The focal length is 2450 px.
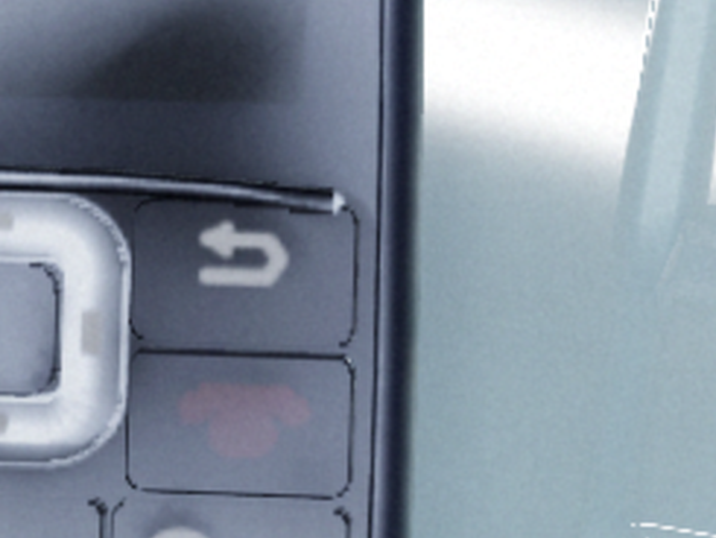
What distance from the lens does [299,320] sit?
0.16m

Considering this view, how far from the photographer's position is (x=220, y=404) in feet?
0.52

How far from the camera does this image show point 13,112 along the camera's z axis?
16.0 centimetres

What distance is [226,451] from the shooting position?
158 mm

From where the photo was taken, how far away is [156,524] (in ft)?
0.52
